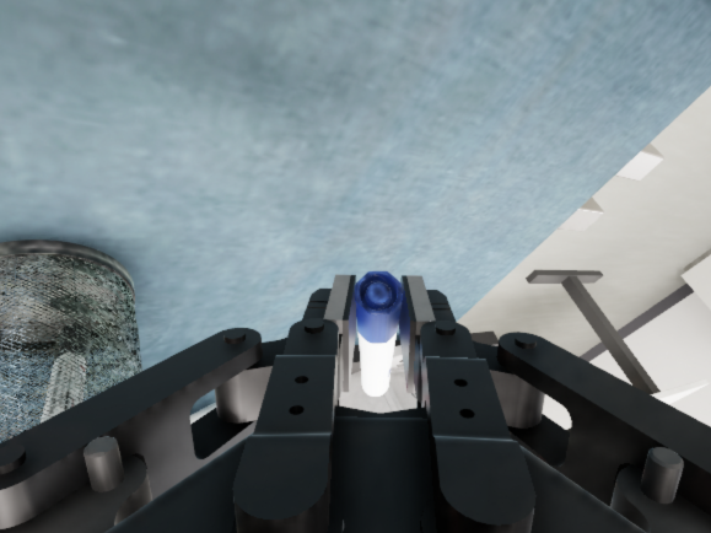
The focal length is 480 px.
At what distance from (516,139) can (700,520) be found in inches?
9.17

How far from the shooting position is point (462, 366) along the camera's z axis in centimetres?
9.3

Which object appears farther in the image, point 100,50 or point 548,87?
point 548,87

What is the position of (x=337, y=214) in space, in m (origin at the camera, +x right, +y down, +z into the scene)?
(-0.010, -0.029, 0.272)

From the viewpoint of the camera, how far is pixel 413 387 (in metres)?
0.131

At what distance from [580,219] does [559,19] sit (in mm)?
285

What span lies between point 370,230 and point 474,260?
0.119 m

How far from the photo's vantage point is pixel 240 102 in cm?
19.4

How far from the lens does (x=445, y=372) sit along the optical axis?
0.297 feet

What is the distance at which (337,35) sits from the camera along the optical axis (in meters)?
0.185

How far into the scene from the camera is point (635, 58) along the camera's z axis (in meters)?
0.254

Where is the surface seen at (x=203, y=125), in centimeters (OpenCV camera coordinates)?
(-6.2, -5.7, 19.7)

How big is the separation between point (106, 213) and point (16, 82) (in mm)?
66

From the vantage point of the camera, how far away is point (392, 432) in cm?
8.4

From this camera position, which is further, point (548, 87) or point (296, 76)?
point (548, 87)

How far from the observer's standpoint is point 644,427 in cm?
8.3

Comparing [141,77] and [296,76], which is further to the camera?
[296,76]
